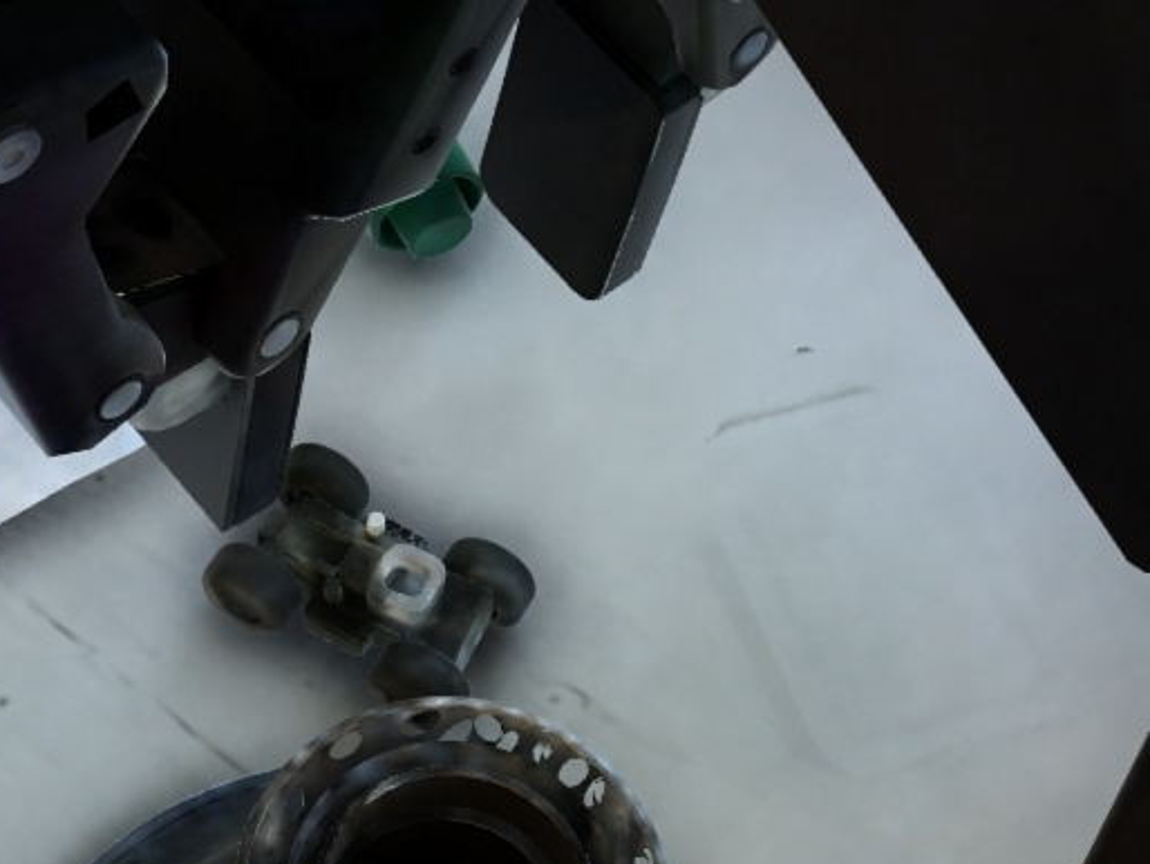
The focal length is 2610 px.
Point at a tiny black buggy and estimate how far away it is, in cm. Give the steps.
Position in the image: (394, 603)
Edges: (262, 523), (475, 646)
Span in the image = √((475 − 262)² + (646 − 523)²) = 246 px
True span ≈ 3.2 cm
Depth = focal length × true span / span in the image = 2610 × 3.2 / 246 = 34.0 cm
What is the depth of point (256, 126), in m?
0.227
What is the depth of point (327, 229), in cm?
23.2
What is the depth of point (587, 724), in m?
0.345
